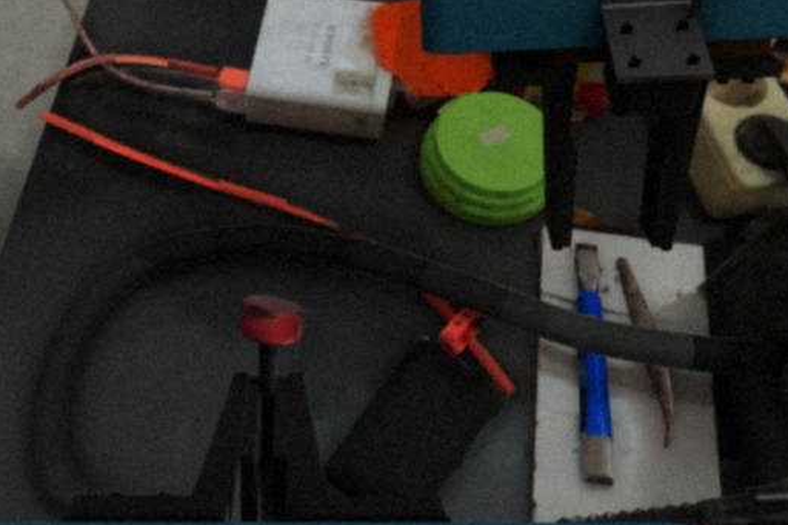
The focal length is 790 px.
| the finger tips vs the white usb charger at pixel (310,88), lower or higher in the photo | Lower. |
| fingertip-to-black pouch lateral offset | 6.6 centimeters to the right. |
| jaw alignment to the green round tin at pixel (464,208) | 10.5 centimeters to the right / 0.4 centimeters up. |
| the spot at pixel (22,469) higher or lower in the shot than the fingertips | Lower. |
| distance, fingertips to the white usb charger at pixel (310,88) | 29.9 centimeters. |
